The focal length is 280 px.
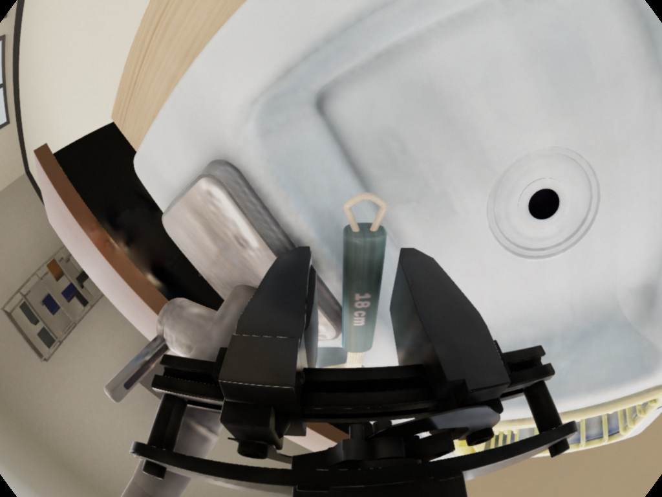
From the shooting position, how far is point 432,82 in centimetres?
9.7

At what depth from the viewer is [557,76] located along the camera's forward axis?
7.1 centimetres

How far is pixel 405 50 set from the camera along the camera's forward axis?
9.2cm

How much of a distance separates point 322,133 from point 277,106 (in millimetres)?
35

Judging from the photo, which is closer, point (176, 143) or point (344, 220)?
point (176, 143)

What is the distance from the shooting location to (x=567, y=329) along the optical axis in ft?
0.435

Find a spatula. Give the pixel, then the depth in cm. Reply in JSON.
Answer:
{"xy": [367, 270], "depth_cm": 8.6}

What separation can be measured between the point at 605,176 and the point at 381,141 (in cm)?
11.8

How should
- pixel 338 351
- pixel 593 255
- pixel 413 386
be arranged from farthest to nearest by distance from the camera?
pixel 338 351
pixel 593 255
pixel 413 386

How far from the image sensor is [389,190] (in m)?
0.138

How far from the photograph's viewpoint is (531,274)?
13.3 cm

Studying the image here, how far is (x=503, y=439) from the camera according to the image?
7.88 inches

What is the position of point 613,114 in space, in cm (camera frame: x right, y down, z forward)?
(12.7, -6.0, 6.6)

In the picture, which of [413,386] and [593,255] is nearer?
[413,386]

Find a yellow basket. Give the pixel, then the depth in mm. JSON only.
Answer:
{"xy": [575, 417], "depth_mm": 100}

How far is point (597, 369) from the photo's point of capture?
0.337ft

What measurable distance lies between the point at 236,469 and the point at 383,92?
0.445 feet

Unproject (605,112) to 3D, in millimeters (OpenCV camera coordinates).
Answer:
(122, -61, 68)

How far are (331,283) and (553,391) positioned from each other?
158 mm
